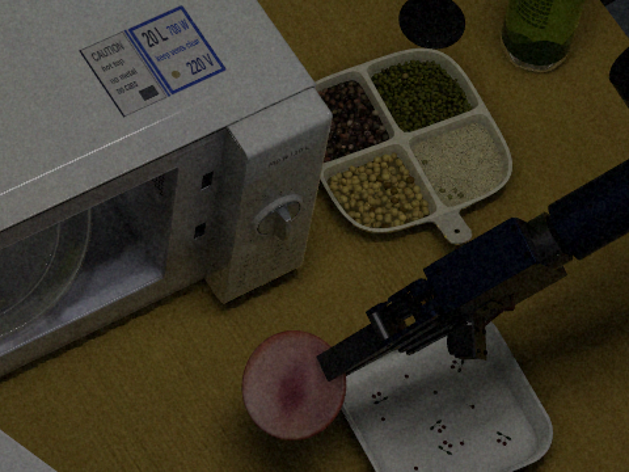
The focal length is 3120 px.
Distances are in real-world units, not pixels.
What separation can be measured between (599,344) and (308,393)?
0.30 m

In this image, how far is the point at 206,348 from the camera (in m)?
2.54

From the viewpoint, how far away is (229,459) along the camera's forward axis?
8.178 ft

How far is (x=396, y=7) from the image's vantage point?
2.73 m

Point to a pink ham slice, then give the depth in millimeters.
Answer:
(283, 371), 2413 millimeters

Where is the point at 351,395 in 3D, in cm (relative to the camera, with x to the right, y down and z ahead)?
(3.0, 12.9, 252.8)

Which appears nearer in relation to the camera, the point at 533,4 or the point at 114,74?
the point at 114,74

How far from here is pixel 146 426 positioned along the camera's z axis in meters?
2.50

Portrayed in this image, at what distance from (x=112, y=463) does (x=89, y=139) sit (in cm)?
29.3

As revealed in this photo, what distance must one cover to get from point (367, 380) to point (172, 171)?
0.27 meters

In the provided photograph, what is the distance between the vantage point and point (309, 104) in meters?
2.37

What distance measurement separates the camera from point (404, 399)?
99.64 inches

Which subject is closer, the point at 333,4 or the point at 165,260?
the point at 165,260

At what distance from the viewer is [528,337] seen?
2577 mm

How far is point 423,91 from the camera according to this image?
2.68 meters

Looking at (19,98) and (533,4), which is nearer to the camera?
(19,98)

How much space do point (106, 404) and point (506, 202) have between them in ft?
1.29

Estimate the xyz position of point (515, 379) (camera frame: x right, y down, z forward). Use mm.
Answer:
(164, 117, 2537)
